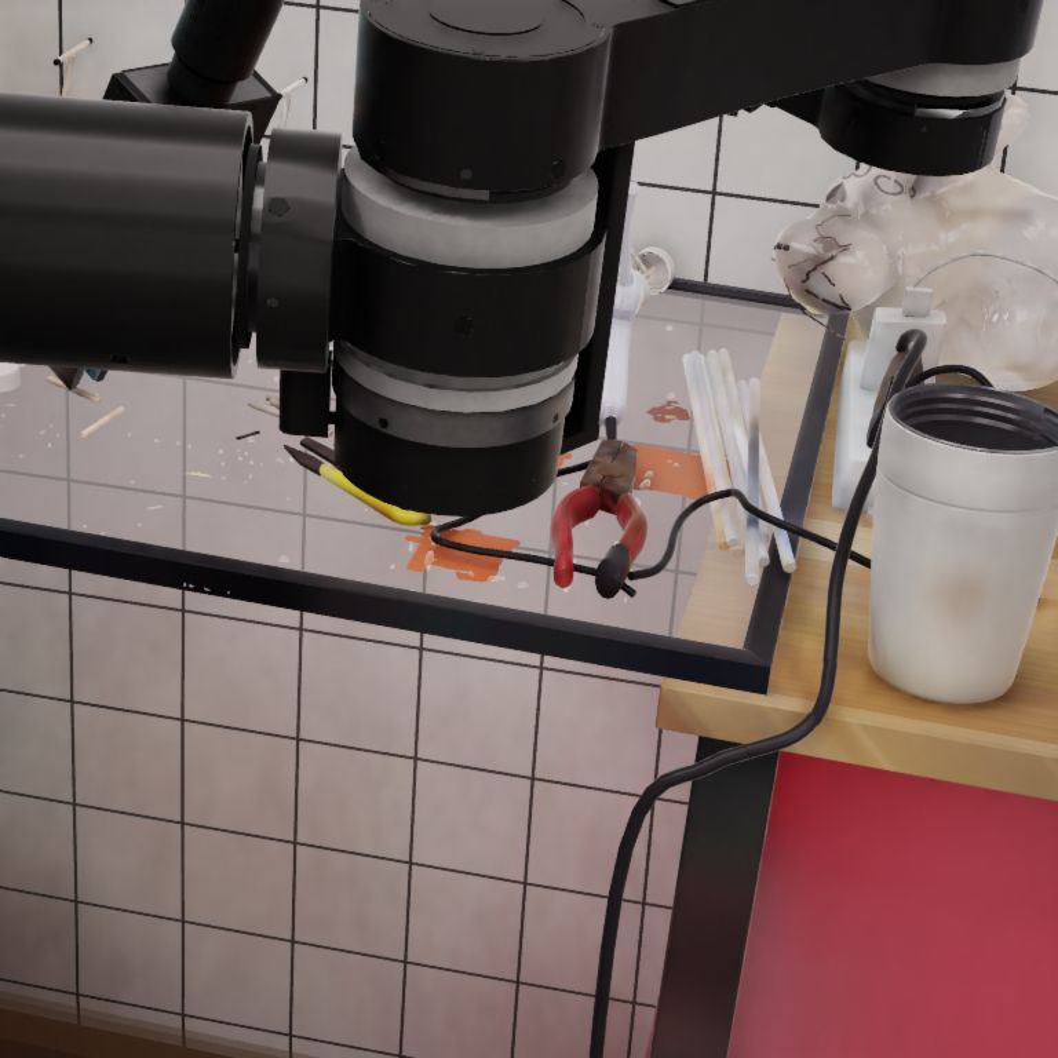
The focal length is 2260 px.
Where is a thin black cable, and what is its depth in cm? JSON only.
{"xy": [752, 510], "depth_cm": 123.5}
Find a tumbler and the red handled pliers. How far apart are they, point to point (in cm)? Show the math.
Tumbler: at (949, 491), depth ≈ 106.5 cm
Red handled pliers: at (615, 477), depth ≈ 127.8 cm
Offset across the image ≈ 15.0 cm
Depth offset = 127.8 - 106.5 = 21.3 cm
Distance = sqrt(offset across the image^2 + depth offset^2) = sqrt(15.0^2 + 21.3^2) = 26.1 cm
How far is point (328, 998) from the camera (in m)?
1.994
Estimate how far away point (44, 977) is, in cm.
205.0
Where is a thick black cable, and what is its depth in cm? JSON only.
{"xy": [803, 732], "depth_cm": 107.5}
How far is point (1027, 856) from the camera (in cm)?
118.3
